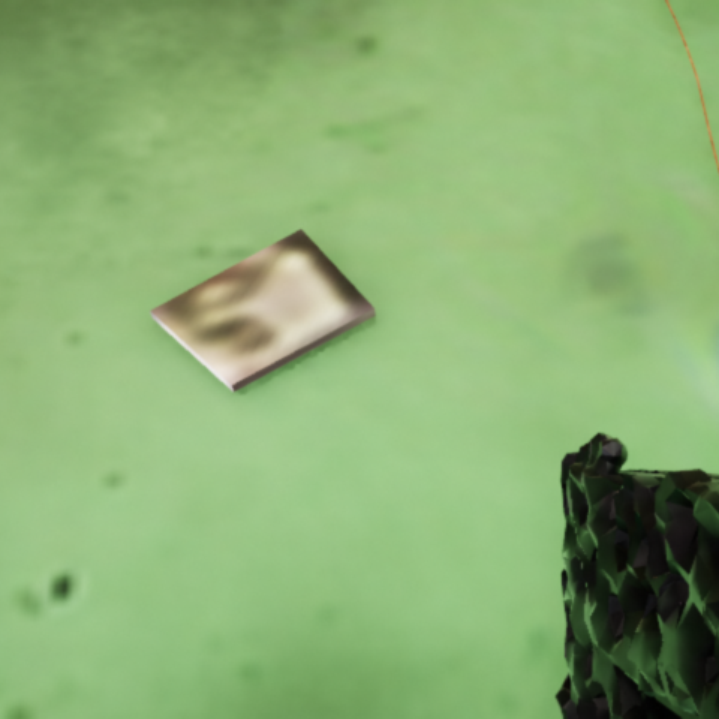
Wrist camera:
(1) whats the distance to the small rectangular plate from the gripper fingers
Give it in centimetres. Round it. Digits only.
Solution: 6
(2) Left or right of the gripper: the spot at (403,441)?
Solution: right
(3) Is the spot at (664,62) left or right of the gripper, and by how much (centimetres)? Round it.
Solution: right: 6
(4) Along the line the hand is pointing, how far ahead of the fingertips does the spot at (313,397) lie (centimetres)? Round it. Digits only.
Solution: 6
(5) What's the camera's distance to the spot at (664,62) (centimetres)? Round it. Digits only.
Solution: 19
